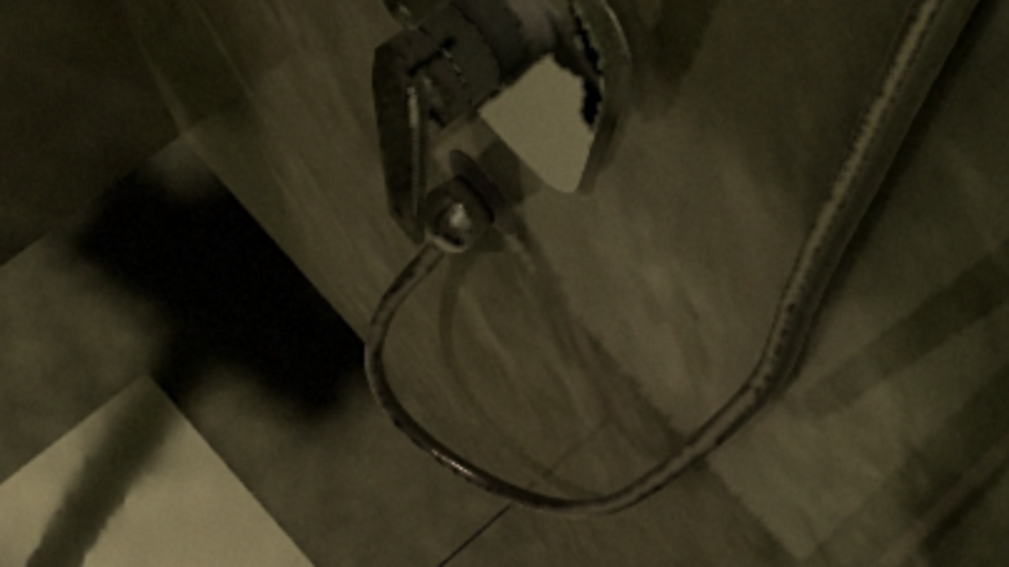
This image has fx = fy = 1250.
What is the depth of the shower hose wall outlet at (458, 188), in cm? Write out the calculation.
Physical size ≈ 5.5 cm
Opposite edges: (448, 154), (475, 239)
Apparent size = √((475 - 448)² + (239 - 154)²) = 89 px
Depth = focal length × physical size / apparent size = 1250 × 5.5 / 89 = 77.2 cm
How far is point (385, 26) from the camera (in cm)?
68.1
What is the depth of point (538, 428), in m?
1.10
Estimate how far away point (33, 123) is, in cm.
135.6
